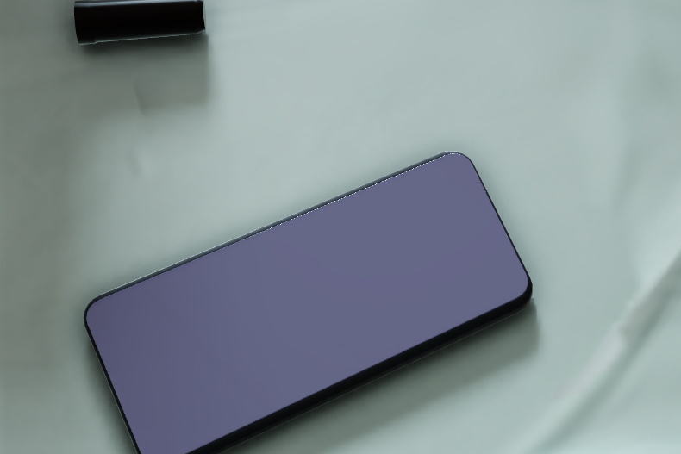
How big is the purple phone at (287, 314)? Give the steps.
Real size ≈ 14.8 cm
Opposite edges: (113, 395), (500, 217)
Apparent size = sqrt((500 - 113)^2 + (395 - 217)^2) = 426 px
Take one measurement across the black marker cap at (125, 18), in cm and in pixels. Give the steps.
Real size ≈ 4.8 cm
Opposite edges: (75, 22), (205, 13)
Apparent size = sqrt((205 - 75)^2 + (22 - 13)^2) = 130 px
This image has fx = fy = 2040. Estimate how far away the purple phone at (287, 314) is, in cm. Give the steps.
Distance from the camera = focal length * real size / apparent size = 2040 * 14.8 / 426 = 70.9 cm
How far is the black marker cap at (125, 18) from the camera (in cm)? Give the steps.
Distance from the camera = focal length * real size / apparent size = 2040 * 4.8 / 130 = 75.3 cm
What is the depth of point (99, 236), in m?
0.728
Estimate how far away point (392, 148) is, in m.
0.742
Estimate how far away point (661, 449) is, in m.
0.683
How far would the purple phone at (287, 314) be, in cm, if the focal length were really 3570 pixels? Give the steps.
Distance from the camera = focal length * real size / apparent size = 3570 * 14.8 / 426 = 124.0 cm
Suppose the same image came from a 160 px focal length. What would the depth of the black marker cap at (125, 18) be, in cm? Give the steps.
Distance from the camera = focal length * real size / apparent size = 160 * 4.8 / 130 = 5.9 cm
